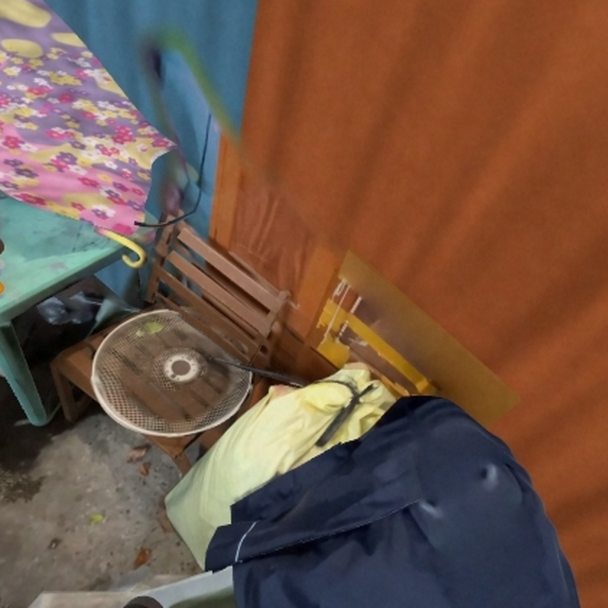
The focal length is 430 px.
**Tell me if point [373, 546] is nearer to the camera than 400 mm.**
no

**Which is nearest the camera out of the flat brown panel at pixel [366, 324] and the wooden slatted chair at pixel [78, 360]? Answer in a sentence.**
The flat brown panel is the nearer one.

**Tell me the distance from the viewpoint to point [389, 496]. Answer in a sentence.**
The depth is 643 mm.

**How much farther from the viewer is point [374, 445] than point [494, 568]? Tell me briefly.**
Just about 155 mm.

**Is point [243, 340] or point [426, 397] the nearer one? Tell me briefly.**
Point [426, 397], by the look of it.

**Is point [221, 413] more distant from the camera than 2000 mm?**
no

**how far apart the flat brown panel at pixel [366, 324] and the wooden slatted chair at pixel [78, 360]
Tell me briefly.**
Around 789 mm.

